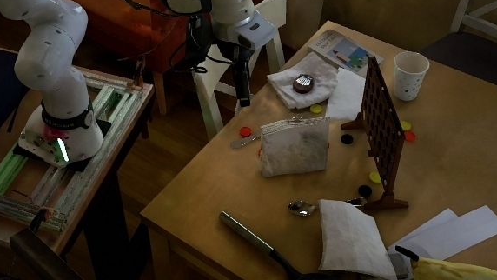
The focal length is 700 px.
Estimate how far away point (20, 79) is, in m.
1.530
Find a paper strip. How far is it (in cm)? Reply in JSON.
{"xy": [449, 216], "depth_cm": 160.8}
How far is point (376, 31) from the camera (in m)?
3.021
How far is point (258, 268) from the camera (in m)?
1.544
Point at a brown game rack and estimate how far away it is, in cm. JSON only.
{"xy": [379, 112], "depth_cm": 161.9}
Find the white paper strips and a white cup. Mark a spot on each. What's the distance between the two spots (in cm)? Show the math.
White paper strips: at (480, 222), depth ≈ 158.9 cm
White cup: at (408, 64), depth ≈ 189.6 cm
Difference across the image ≈ 36.4 cm
Depth difference = 189.6 − 158.9 = 30.7 cm
Straight-line distance = √(difference across the image² + depth difference²) = √(36.4² + 30.7²) = 47.6 cm
